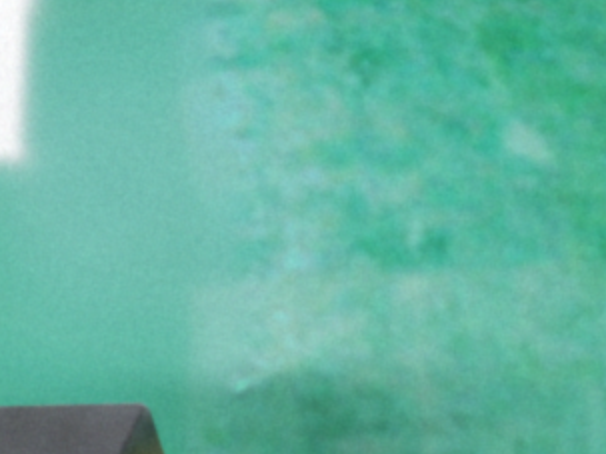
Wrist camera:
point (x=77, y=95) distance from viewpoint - 24 cm
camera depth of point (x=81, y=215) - 22 cm
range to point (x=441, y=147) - 22 cm
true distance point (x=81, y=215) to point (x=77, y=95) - 4 cm
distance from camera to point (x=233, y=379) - 20 cm
